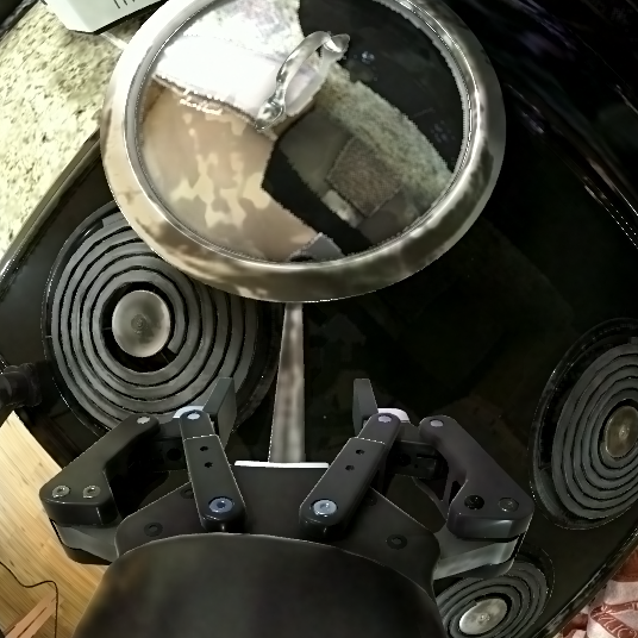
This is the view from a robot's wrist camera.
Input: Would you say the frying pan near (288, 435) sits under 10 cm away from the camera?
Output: No
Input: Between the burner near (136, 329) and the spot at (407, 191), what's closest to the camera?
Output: The spot at (407, 191) is the nearer one.
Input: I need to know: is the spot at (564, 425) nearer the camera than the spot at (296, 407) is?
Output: No
